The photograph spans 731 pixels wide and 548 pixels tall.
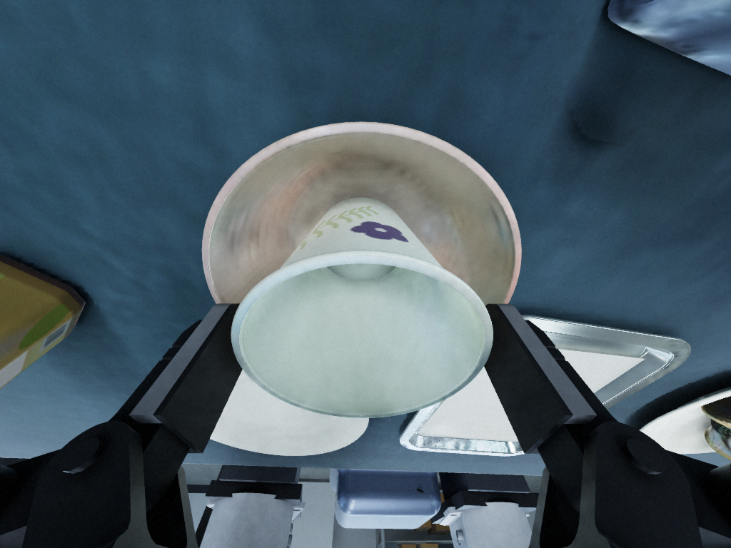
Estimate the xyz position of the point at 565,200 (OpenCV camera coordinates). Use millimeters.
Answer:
(111, -41, 129)

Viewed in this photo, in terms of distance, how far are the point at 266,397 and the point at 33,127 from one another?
9.74 inches

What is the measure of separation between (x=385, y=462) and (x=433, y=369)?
1.293 feet

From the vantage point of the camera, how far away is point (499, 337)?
73 millimetres

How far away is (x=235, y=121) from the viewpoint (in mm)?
107

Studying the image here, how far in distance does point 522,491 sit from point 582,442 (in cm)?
68.9

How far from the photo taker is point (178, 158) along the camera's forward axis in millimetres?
116

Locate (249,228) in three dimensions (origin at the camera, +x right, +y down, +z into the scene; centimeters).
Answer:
(-4.9, -1.9, 9.8)

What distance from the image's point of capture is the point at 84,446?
42 millimetres

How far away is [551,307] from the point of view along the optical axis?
177mm

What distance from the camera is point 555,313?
180 mm

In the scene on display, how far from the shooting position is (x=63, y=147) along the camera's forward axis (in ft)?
0.370

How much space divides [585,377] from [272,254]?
0.999 feet

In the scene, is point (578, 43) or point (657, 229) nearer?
point (578, 43)

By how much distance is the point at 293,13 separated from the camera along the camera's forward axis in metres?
0.087

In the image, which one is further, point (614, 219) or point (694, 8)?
point (614, 219)

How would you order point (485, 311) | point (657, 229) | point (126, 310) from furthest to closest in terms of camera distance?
point (126, 310) > point (657, 229) > point (485, 311)
